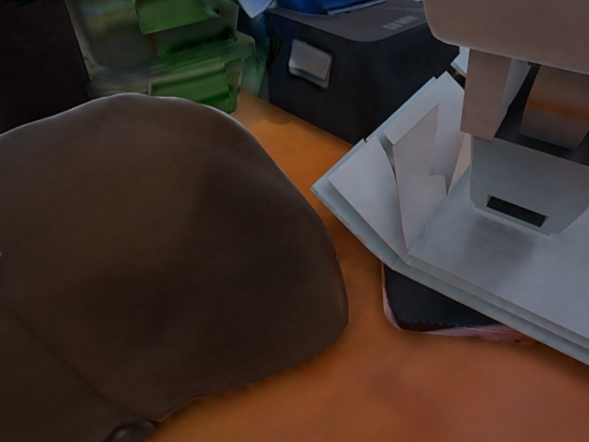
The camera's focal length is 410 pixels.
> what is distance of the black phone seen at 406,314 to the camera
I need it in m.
Around 0.183 meters.
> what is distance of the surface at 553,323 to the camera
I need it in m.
Around 0.177 meters.
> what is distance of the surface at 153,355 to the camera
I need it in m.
Around 0.139 meters.
